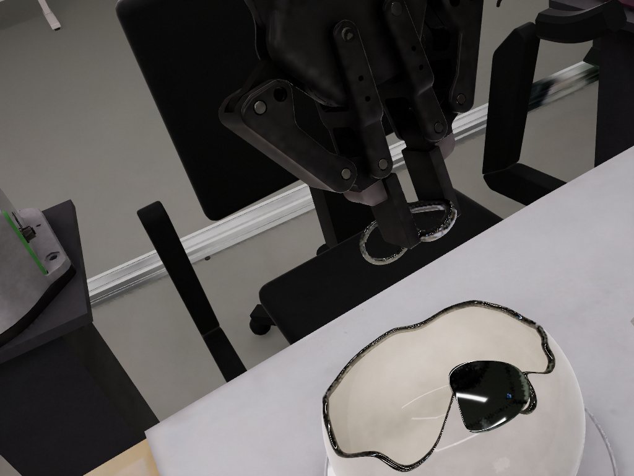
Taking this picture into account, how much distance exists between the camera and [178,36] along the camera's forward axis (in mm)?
757

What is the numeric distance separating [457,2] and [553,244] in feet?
0.97

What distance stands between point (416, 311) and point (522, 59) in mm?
505

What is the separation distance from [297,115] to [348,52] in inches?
26.08

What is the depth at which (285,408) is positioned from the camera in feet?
1.45

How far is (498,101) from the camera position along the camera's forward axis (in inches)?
36.26

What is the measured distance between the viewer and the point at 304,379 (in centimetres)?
45.9

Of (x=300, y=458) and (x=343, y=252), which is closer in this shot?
(x=300, y=458)

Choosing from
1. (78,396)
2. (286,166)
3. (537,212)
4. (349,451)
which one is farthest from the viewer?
(78,396)

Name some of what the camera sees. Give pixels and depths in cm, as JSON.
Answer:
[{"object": "metal keychain", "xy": [400, 252], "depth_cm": 32.0}, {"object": "snap hook", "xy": [444, 224], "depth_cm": 27.3}]

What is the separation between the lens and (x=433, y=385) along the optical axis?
392 mm

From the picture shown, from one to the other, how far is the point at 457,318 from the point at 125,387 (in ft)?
1.90

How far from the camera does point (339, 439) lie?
13.81 inches

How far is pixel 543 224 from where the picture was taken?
0.53m

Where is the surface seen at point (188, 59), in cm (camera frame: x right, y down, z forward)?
(-16.7, -23.2, 77.7)

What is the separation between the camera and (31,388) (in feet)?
2.13

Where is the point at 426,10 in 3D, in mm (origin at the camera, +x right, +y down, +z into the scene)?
(50, -104, 274)
